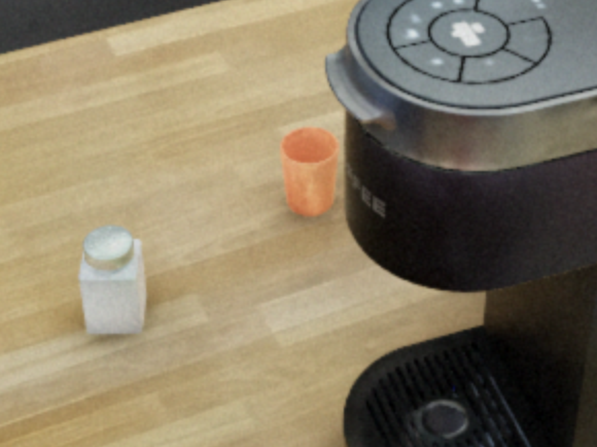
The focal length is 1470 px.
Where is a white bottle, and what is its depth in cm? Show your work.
Pixel: (122, 264)
Endpoints: (112, 224), (112, 333)
Apparent span = 333 - 224 = 109 px
Real span ~ 7.2 cm
Depth = focal length * real span / apparent span = 1470 * 7.2 / 109 = 97.1 cm
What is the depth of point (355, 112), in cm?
66.0
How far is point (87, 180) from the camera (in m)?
1.05
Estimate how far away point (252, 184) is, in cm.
105.1
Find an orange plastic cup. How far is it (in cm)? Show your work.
Pixel: (299, 145)
Endpoints: (309, 128), (309, 215)
Apparent span = 215 - 128 = 87 px
Real span ~ 6.1 cm
Depth = focal length * real span / apparent span = 1470 * 6.1 / 87 = 103.1 cm
